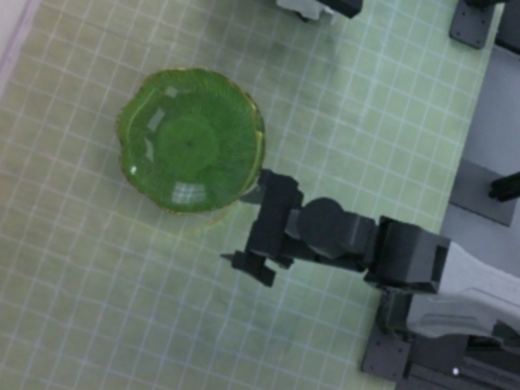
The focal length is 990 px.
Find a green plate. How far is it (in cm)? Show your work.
Position in the image: (213, 122)
Endpoints: (134, 95), (249, 187)
Size in the image = √((249 - 134)² + (187 - 95)²) = 147 px
Real size ≈ 22.4 cm
Depth = focal length · real size / size in the image = 990 · 22.4 / 147 = 150.9 cm
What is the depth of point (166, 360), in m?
1.48
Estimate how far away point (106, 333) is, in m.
1.46
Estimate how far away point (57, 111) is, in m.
1.50
